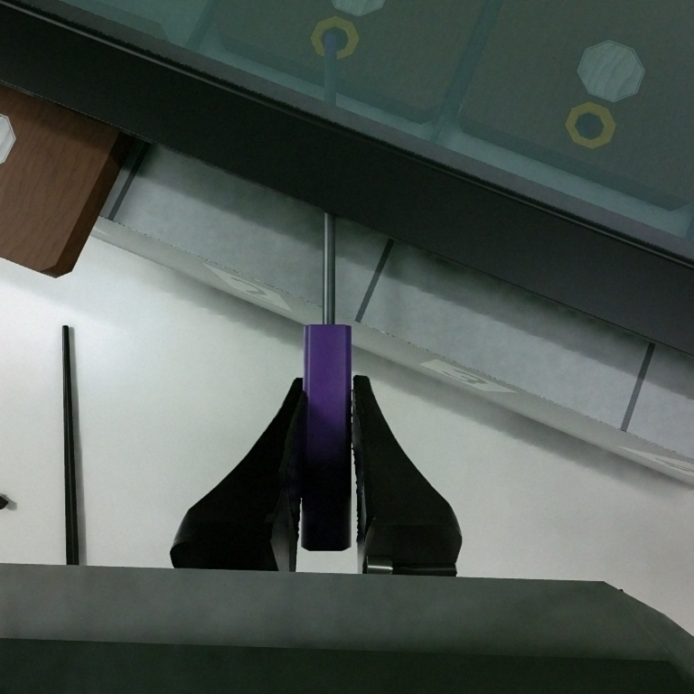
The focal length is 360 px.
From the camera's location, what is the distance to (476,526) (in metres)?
0.267

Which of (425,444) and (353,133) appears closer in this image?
(353,133)

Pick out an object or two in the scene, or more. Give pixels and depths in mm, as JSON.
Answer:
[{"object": "chopstick", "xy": [70, 489], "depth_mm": 266}]

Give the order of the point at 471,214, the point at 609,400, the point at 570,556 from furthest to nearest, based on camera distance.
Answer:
the point at 570,556
the point at 609,400
the point at 471,214

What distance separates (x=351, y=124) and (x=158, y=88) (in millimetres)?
80

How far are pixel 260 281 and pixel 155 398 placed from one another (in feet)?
0.543

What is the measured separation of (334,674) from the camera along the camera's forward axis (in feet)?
0.057

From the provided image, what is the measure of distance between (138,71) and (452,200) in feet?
0.453

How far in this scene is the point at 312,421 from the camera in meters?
0.130

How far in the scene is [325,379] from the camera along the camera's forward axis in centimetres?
13.1

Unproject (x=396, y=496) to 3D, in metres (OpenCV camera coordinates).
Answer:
(0.012, 0.036, 0.088)

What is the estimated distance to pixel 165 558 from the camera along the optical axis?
0.876 ft

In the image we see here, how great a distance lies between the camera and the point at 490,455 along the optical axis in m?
0.272

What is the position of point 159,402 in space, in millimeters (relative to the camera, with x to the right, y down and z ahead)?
(-145, 43, 278)

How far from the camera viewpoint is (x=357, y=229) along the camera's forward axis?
0.176 m

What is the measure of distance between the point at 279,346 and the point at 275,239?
11.9 cm

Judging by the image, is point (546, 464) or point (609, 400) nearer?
point (609, 400)

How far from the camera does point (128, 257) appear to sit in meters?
0.290
